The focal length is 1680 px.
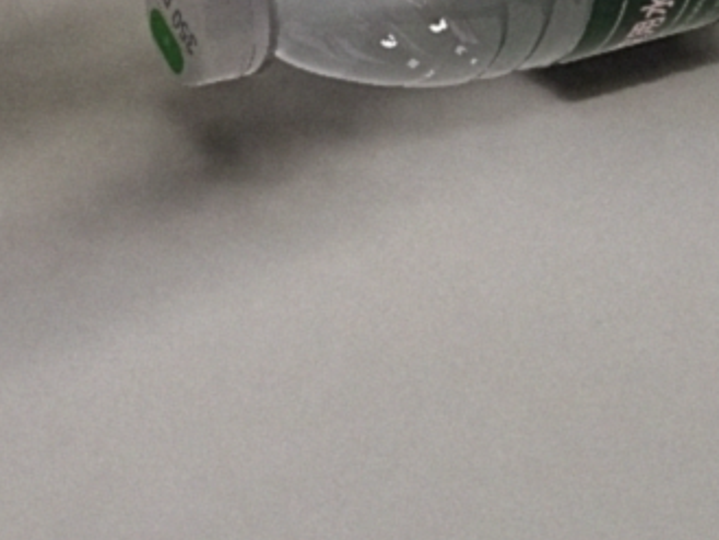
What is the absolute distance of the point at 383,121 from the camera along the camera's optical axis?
40.8 centimetres

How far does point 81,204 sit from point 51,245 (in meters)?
0.02

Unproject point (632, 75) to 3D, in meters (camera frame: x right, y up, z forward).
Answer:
(0.070, 0.050, 0.437)

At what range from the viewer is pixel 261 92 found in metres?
0.41

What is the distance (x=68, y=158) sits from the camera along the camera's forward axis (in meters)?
0.38

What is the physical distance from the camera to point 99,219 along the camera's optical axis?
14.33 inches

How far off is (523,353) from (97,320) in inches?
3.40

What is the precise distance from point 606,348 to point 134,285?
0.10 meters

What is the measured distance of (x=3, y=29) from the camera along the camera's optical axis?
0.42m

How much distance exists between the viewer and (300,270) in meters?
0.36

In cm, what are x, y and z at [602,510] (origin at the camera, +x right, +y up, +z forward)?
(4.4, -4.3, 31.0)

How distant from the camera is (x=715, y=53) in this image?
45.1 centimetres

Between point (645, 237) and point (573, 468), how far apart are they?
0.08 metres

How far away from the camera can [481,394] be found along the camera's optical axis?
0.33 meters

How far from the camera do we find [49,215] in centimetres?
36.3

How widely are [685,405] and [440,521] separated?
0.202 ft

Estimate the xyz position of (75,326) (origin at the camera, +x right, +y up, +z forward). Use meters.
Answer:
(-0.057, -0.011, 0.335)
